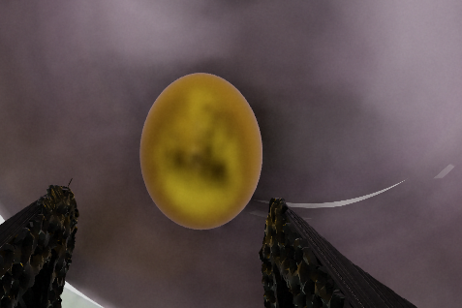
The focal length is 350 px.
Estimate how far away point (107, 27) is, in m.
0.13
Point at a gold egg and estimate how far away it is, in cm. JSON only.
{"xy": [214, 173], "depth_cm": 10.5}
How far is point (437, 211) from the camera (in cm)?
12.0
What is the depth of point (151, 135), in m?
0.11
